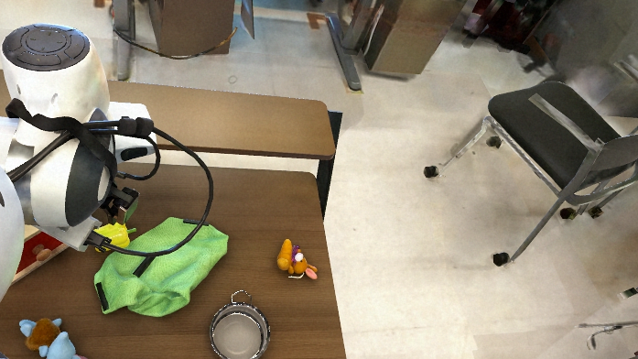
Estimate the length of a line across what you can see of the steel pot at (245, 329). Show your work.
True size ≈ 9.6 cm
Edge pixels: (210, 324), (268, 324)
Size in pixels = 268 - 210 = 58 px
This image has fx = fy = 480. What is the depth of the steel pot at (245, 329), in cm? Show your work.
Distance from the camera = focal length × true size / size in pixels = 480 × 9.6 / 58 = 79.4 cm
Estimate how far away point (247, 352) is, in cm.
79.4
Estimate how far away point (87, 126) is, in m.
0.41
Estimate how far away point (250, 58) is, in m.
2.30
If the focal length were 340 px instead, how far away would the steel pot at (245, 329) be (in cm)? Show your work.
Distance from the camera = focal length × true size / size in pixels = 340 × 9.6 / 58 = 56.3 cm
